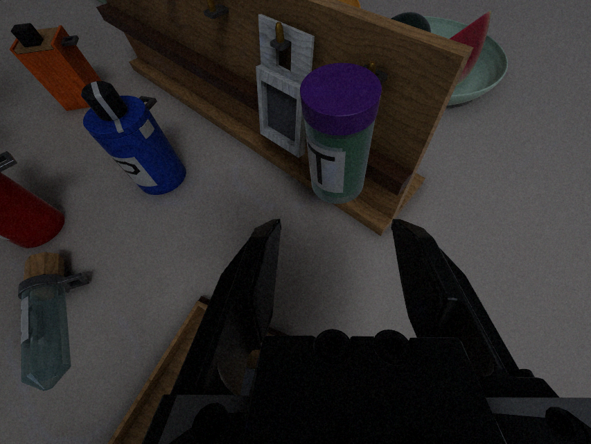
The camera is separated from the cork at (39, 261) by 22.9 cm.
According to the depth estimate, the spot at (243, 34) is 20.8 cm from the camera.
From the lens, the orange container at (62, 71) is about 32.7 cm away.
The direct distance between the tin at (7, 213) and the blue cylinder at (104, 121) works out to 10.4 cm.
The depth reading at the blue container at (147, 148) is 24.0 cm.
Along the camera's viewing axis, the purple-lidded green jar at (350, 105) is 12.0 cm out.
